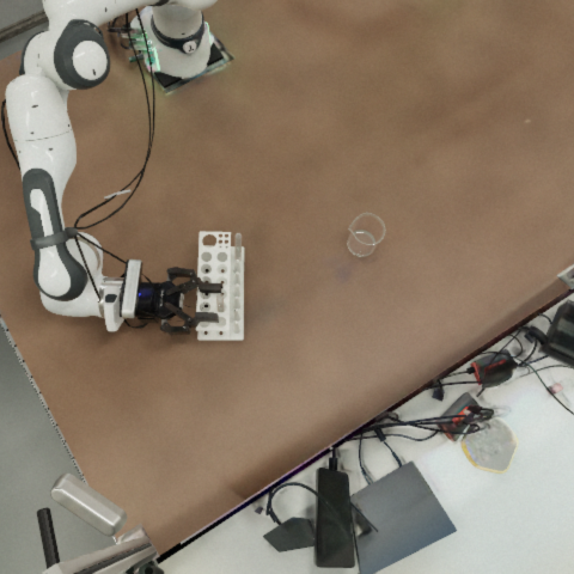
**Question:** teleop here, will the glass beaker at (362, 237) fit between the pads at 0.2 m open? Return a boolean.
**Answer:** true

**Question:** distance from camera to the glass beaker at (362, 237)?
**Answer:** 1.70 m

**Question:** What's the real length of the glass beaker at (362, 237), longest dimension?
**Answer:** 0.11 m

